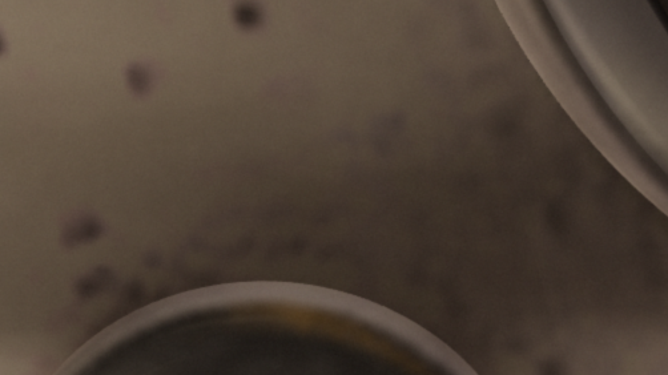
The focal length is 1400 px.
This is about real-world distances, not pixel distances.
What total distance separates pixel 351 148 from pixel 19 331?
1.48 inches

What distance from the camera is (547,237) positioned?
0.438 feet

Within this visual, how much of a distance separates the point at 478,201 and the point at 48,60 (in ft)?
0.139

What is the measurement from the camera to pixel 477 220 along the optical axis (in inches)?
5.25

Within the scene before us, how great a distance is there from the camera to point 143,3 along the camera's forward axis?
0.422 feet

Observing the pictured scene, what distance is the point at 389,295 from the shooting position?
135 millimetres

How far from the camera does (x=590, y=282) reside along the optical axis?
13.5cm

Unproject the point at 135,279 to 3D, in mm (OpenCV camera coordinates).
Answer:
(-19, 9, 135)

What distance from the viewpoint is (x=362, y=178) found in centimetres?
13.2

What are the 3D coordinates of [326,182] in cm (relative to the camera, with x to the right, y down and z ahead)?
(-0.1, 0.0, 13.3)

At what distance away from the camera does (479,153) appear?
0.432ft

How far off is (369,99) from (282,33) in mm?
10

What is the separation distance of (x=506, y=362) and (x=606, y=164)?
0.022m

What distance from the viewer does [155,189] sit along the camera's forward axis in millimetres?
133

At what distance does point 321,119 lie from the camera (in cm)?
13.1

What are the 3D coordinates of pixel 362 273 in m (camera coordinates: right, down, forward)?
(0.003, 0.008, 0.135)
